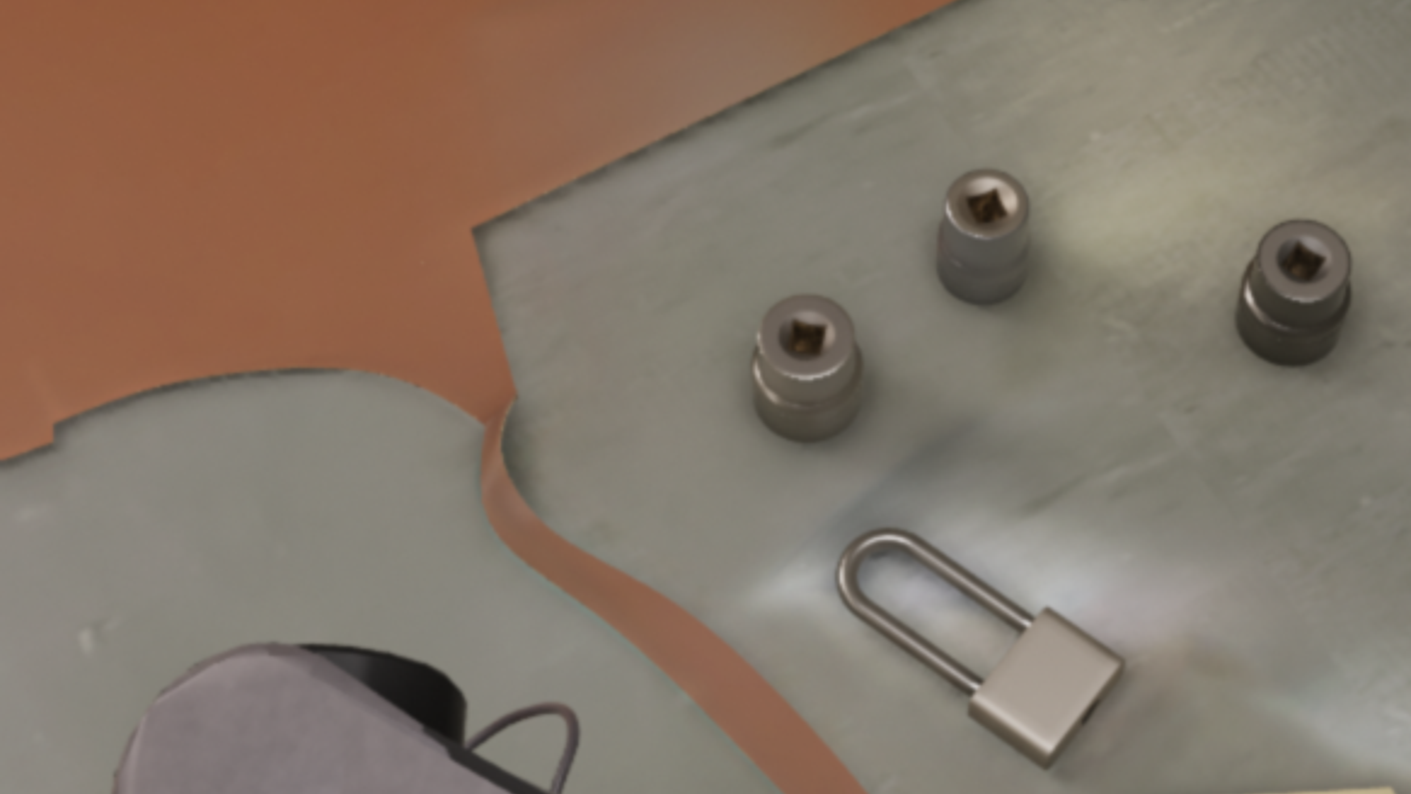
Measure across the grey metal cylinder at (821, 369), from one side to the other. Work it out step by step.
True span ≈ 4.1 cm
Opposite edges: (750, 369), (864, 369)
Apparent span = 864 − 750 = 114 px
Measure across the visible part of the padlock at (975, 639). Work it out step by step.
True span ≈ 10.7 cm
Opposite edges: (844, 548), (1090, 718)
Apparent span = √((1090 − 844)² + (718 − 548)²) = 299 px
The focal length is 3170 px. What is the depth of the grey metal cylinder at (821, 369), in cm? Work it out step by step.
Distance = focal length × true span ÷ apparent span = 3170 × 4.1 ÷ 114 = 114.0 cm
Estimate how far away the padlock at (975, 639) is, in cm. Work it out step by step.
Distance = focal length × true span ÷ apparent span = 3170 × 10.7 ÷ 299 = 113.4 cm
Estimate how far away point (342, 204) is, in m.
1.200
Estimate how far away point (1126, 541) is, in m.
1.142
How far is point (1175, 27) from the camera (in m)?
1.250
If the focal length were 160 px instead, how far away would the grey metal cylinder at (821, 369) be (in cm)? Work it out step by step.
Distance = focal length × true span ÷ apparent span = 160 × 4.1 ÷ 114 = 5.8 cm
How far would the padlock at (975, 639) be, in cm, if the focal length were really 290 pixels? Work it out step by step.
Distance = focal length × true span ÷ apparent span = 290 × 10.7 ÷ 299 = 10.4 cm
